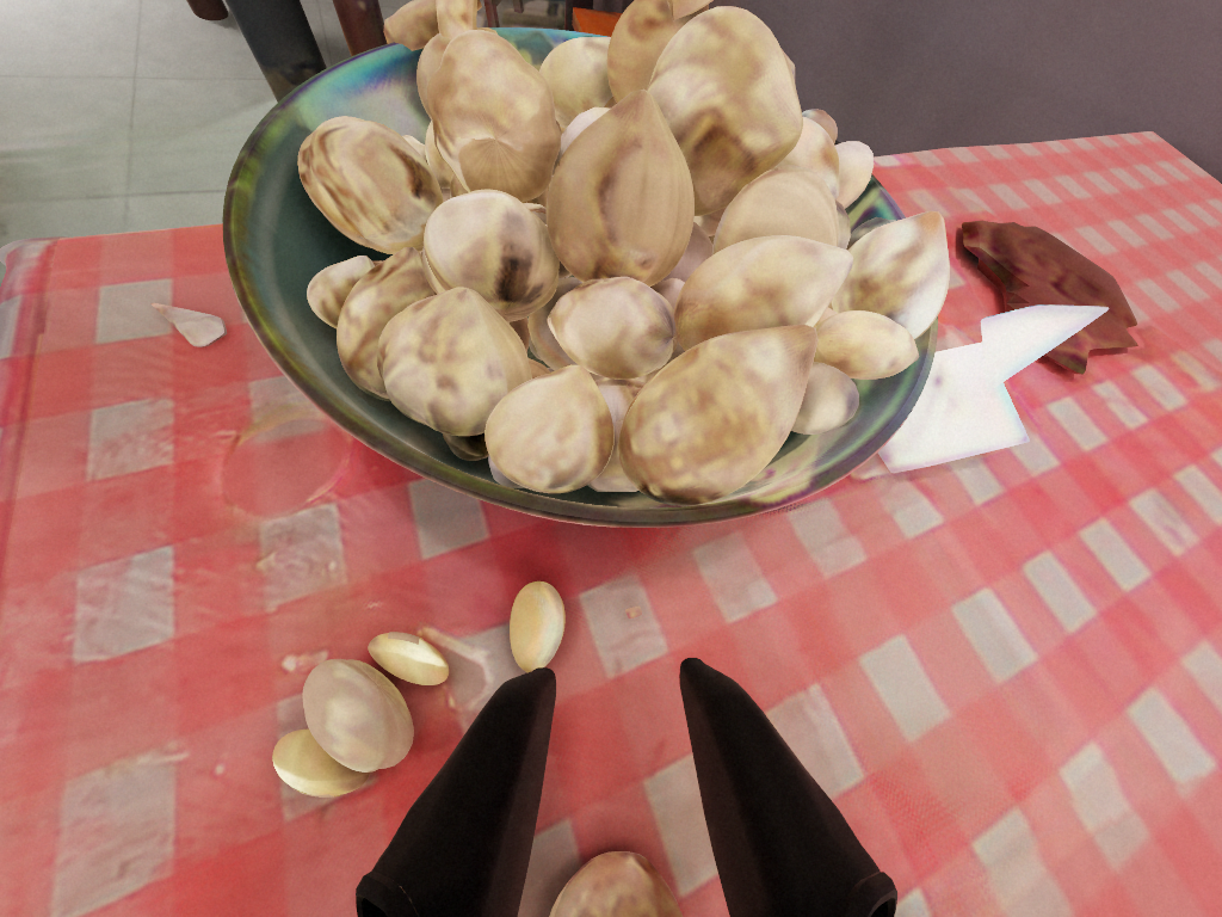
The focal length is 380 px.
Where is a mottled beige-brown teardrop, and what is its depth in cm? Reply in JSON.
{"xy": [689, 436], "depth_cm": 9.0}
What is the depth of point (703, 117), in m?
0.11
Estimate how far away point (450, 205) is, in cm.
11.2
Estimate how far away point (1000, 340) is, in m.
0.20
